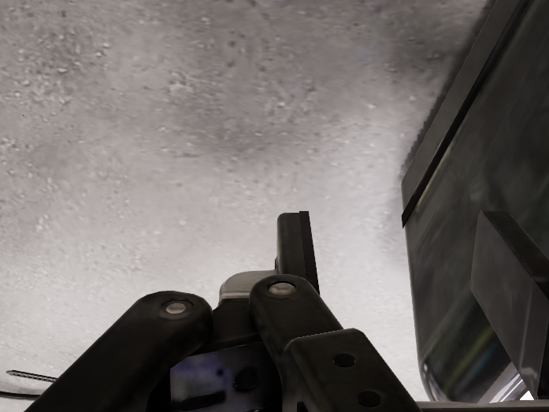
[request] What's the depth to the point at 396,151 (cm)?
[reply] 44.2 cm.
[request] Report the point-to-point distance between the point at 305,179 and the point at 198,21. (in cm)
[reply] 12.8 cm.
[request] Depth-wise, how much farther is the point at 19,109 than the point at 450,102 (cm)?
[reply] 5.8 cm.
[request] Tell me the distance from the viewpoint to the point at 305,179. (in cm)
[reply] 46.2 cm.
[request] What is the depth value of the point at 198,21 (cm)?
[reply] 39.3 cm.
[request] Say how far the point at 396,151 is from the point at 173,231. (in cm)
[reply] 17.2 cm.
